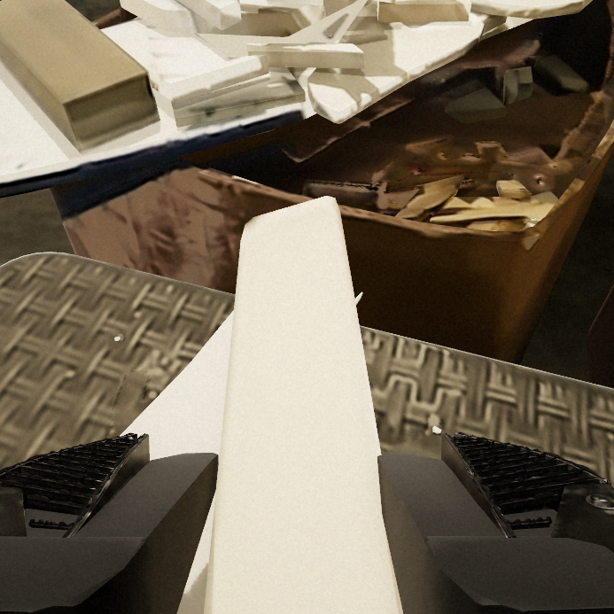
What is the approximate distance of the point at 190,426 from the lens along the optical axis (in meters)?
0.20

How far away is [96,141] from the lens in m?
0.32

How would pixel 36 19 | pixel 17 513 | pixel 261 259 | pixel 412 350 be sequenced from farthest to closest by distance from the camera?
pixel 36 19 > pixel 412 350 > pixel 261 259 > pixel 17 513

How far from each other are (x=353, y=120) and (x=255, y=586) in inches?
17.63

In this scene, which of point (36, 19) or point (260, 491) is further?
point (36, 19)

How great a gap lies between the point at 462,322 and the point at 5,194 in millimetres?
273

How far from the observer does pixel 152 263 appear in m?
0.43

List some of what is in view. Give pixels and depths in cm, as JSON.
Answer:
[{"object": "tan rectangular block", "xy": [106, 83], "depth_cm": 30.8}]

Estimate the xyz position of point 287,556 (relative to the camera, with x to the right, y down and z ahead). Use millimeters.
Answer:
(-5, 58, 130)

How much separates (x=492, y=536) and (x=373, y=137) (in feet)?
1.44

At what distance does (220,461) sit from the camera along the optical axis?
0.483 ft

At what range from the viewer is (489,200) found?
0.41 meters

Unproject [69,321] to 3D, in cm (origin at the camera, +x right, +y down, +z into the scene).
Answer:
(-10.1, 0.6, 23.9)

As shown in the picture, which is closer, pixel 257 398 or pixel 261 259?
pixel 257 398

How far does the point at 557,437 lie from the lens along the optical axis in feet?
0.65

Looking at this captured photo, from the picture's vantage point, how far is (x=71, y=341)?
0.23 metres

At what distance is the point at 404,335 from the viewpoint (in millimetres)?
349

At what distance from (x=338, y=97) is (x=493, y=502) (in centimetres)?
28.9
